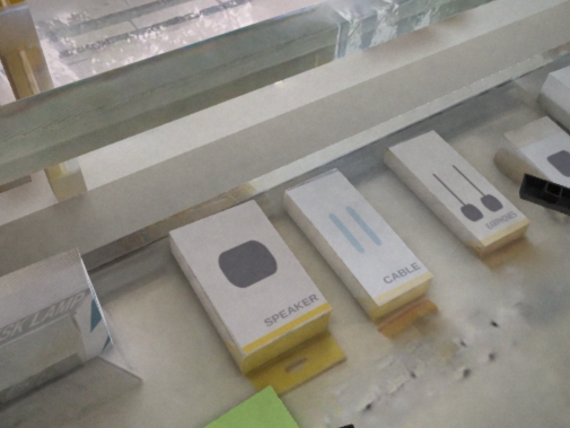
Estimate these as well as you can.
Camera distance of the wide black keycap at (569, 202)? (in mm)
366

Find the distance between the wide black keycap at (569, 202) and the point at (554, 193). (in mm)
11

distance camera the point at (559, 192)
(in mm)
362

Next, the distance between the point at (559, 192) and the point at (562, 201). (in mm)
9

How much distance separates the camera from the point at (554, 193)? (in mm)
367

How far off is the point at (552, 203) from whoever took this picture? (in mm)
358

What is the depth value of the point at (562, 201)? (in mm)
367

